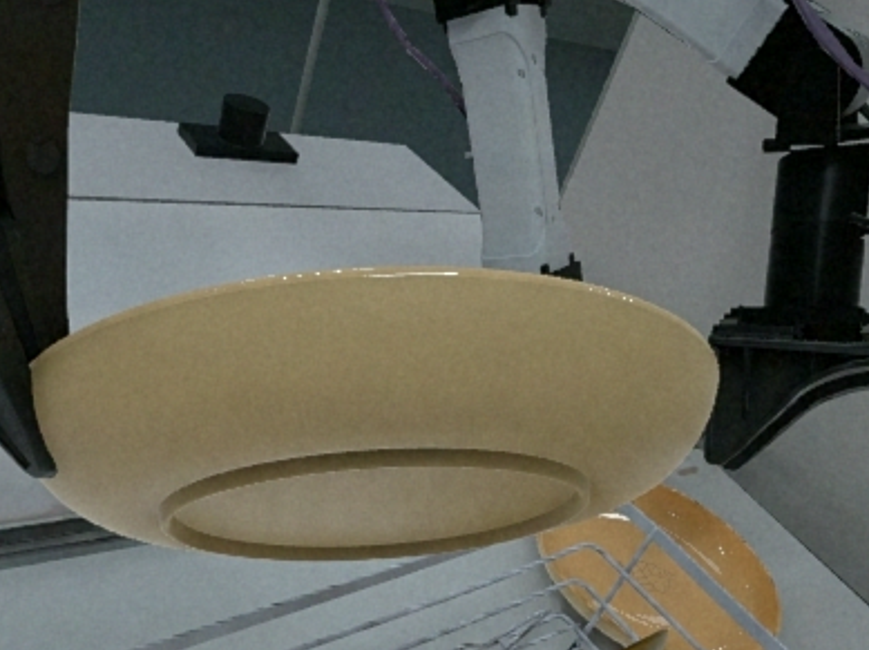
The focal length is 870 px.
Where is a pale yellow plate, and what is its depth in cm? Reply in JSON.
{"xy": [302, 392], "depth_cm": 17.3}
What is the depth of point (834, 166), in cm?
54.1
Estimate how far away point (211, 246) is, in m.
0.891
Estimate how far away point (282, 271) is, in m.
0.895
